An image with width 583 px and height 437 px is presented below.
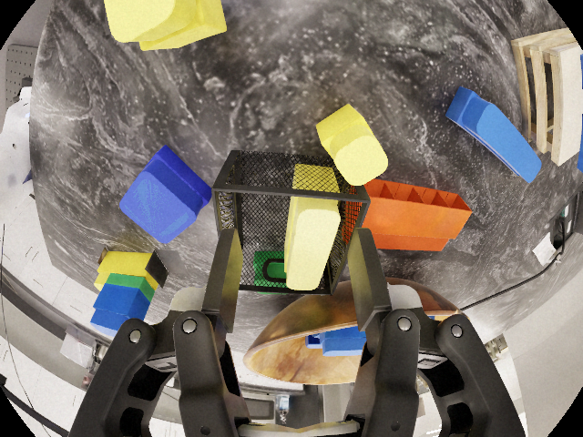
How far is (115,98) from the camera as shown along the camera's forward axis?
13.9 centimetres

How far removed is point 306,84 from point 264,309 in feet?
1.054

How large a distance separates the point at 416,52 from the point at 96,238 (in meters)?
0.424

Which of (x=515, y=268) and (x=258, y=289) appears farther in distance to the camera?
(x=515, y=268)

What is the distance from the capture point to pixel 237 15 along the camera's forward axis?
111mm

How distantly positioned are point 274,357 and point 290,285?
25.0cm

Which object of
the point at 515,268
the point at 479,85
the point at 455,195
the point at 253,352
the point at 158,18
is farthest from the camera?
the point at 515,268

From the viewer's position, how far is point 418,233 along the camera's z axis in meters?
0.198

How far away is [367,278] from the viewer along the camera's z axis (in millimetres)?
74

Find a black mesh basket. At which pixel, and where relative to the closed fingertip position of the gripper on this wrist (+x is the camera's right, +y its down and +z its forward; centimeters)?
(221,183), offset (-4.5, -3.2, 3.6)

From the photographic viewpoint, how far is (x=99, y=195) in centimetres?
20.3

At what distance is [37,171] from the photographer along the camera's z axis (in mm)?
171

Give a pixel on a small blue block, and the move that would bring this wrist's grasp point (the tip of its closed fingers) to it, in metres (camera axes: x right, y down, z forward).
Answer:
(164, 217), offset (-0.109, -0.011, 0.074)

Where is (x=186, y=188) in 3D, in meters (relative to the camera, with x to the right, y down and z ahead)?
(-0.086, -0.024, 0.175)

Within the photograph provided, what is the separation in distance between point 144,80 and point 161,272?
0.235 m

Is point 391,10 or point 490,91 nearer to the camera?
point 391,10

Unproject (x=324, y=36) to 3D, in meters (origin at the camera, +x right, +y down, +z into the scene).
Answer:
(0.023, -0.124, 0.123)

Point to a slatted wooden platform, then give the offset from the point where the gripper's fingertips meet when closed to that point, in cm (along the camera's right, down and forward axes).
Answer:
[543,146], offset (24.6, -8.1, 2.0)

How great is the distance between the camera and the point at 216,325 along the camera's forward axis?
6.5cm

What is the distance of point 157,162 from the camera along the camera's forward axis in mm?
159
